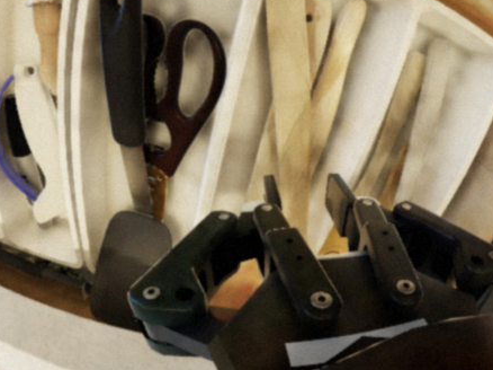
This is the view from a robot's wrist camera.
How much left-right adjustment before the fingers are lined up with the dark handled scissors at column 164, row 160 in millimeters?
90 left
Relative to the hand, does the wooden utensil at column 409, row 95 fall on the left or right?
right
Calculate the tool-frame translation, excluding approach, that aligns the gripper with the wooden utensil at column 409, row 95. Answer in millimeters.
91 right, then 54 up
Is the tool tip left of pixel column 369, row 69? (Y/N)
Y
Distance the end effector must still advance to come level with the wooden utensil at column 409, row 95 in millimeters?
43
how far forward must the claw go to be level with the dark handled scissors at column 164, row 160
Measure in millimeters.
36
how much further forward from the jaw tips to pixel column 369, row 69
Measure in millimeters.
32
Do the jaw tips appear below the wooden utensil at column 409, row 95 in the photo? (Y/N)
Y
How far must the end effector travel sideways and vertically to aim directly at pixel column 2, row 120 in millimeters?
240 left, then 44 up
